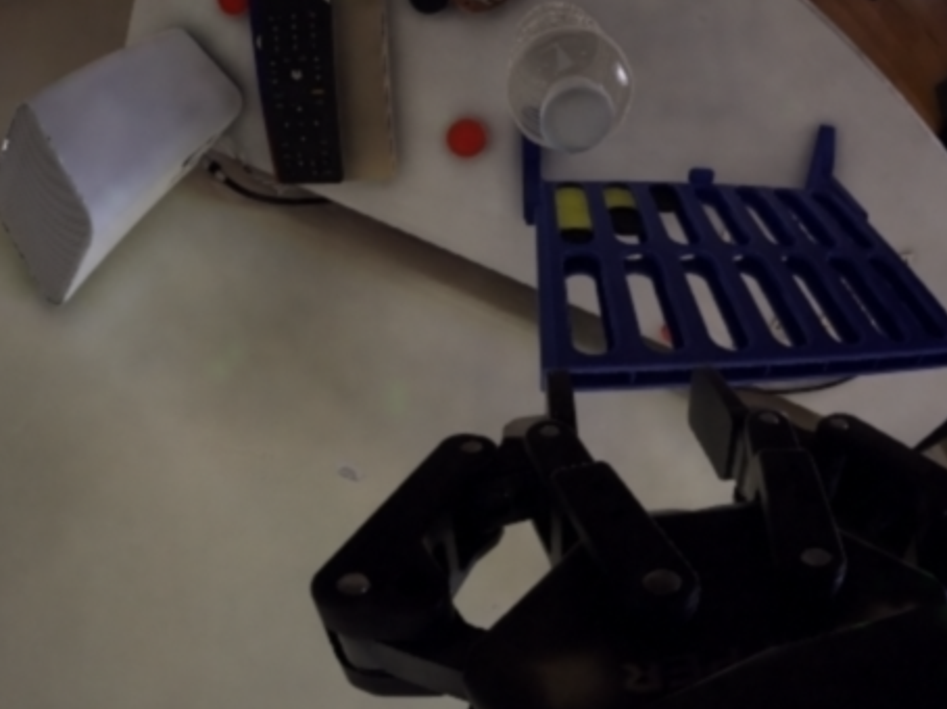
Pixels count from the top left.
| forward TCP travel left to the black remote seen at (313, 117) | 21.2 centimeters |
| hand lateral shift for the black remote | 19.0 centimeters to the left |
| hand-frame displacement to the white router seen at (113, 157) | 27.6 centimeters to the left / 10.0 centimeters up / 9.0 centimeters forward |
| gripper-frame offset to pixel (209, 113) | 27.0 centimeters to the left / 13.0 centimeters up / 19.2 centimeters forward |
| the blue rack seen at (908, 322) range from camera | 26.3 centimeters |
| claw alignment to pixel (280, 17) | 20.4 centimeters to the left / 19.0 centimeters up |
